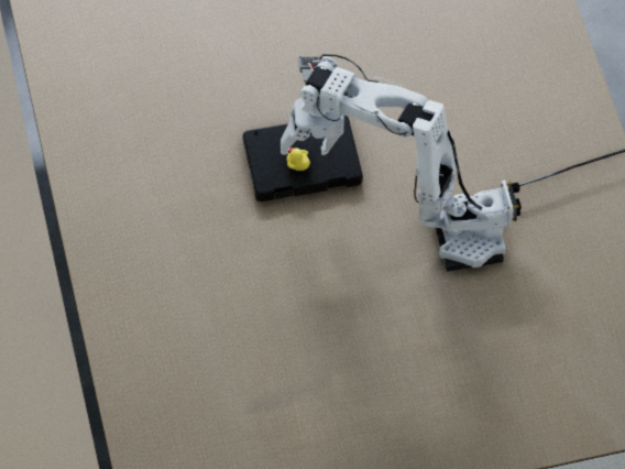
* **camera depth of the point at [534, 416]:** 337 centimetres
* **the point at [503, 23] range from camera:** 371 centimetres
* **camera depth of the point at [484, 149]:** 359 centimetres
